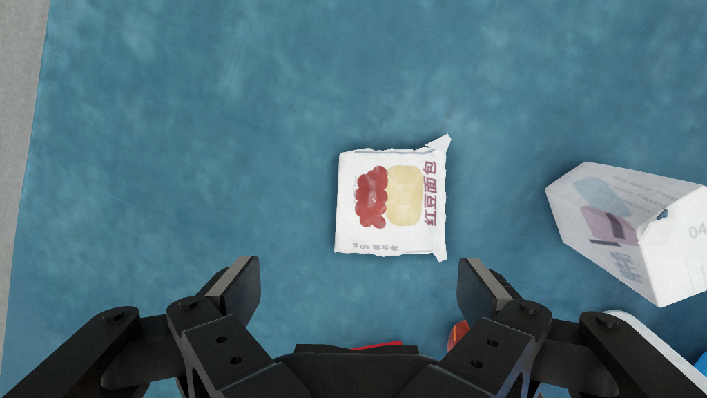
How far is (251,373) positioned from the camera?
68 mm

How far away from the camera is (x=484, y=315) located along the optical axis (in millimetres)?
115

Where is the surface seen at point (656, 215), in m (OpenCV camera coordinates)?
(0.167, 0.009, 0.188)

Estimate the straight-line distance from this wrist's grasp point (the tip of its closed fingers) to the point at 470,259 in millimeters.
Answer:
48

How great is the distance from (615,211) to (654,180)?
1.16 inches

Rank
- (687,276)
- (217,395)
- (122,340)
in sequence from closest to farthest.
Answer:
1. (217,395)
2. (122,340)
3. (687,276)

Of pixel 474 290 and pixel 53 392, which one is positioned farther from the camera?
pixel 474 290

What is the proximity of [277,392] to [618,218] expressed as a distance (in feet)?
0.747

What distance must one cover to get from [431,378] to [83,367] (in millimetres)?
76

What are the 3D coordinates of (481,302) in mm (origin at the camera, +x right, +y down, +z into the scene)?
(44, 36, 118)

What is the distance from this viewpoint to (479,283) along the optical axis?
0.120 meters

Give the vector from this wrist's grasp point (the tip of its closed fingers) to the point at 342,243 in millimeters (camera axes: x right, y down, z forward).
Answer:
(-11, 6, 143)

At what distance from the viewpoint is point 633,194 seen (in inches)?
8.37

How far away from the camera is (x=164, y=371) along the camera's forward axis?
98 millimetres

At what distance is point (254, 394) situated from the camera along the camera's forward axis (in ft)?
0.195

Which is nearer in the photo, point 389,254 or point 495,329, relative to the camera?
point 495,329

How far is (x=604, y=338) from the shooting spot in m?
0.087

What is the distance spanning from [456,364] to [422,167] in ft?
0.687

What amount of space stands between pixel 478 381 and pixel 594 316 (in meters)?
0.054

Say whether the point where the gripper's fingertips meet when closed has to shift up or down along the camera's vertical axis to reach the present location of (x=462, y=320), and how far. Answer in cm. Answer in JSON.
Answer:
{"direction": "down", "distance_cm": 8.3}

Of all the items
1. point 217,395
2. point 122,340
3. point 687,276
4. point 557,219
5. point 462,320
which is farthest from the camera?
point 462,320

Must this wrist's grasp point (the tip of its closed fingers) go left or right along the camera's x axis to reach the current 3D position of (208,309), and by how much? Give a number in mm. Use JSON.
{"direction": "left", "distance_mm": 45}

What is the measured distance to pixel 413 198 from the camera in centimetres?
27.5

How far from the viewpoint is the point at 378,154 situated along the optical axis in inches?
10.84

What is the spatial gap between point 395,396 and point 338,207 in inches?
8.79

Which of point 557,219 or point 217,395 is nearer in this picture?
point 217,395

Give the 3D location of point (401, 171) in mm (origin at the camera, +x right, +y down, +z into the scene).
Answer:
(38, -22, 271)
